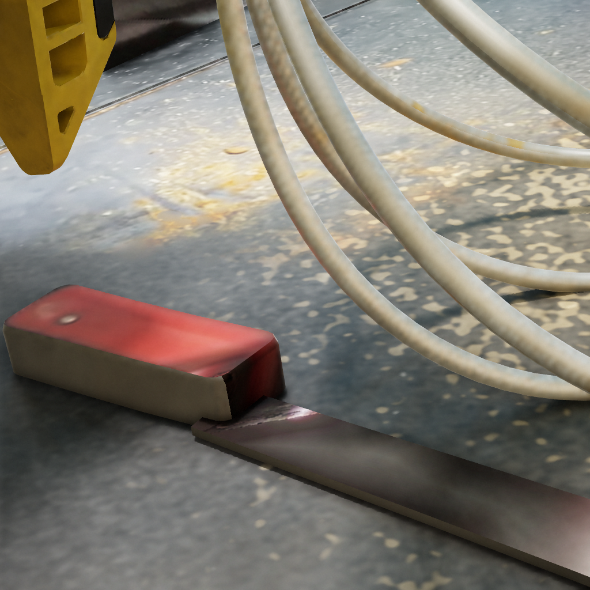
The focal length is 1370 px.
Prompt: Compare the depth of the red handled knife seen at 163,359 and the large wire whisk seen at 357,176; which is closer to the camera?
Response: The large wire whisk

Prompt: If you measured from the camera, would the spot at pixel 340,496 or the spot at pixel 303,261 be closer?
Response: The spot at pixel 340,496

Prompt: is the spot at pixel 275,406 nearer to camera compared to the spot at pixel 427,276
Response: Yep

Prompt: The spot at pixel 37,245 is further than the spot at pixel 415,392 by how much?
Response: 10.8cm

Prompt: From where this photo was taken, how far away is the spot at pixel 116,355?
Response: 34.1cm

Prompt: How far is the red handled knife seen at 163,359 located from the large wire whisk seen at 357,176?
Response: 11.3cm

